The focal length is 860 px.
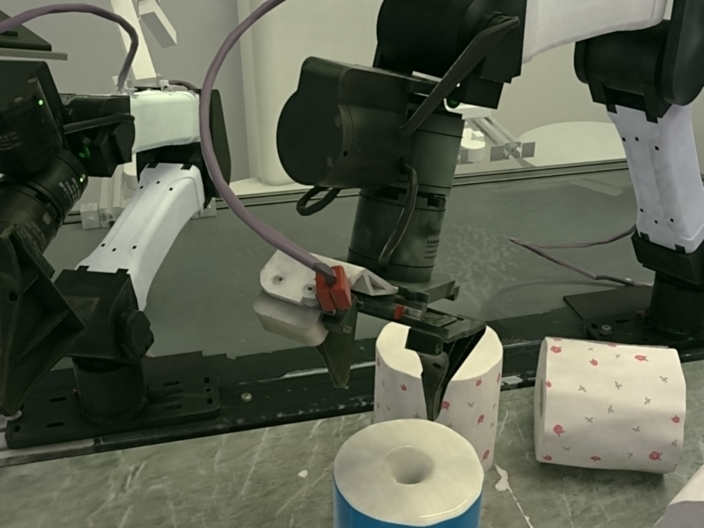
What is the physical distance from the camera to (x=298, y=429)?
2.687 feet

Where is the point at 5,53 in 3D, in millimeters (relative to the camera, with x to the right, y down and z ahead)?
(-384, -233, 948)

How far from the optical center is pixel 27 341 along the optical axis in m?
0.583

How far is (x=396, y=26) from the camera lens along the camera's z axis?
52.0 cm

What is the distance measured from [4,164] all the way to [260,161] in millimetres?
1418

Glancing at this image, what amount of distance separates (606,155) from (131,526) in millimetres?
1866

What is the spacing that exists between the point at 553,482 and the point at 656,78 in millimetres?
352

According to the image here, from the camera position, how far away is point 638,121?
730 millimetres

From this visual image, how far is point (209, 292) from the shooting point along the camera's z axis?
105.9 centimetres

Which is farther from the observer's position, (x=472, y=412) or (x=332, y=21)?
(x=332, y=21)

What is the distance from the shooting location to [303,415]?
84.0 cm

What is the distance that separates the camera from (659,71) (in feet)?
2.208

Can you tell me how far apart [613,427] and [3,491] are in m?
0.527

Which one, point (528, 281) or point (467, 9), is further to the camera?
point (528, 281)

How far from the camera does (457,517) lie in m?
0.578

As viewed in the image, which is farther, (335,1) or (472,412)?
(335,1)

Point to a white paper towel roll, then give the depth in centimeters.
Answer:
(621, 421), 70.6 centimeters

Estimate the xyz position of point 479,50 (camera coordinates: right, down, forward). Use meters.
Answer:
(0.072, -0.120, 0.482)
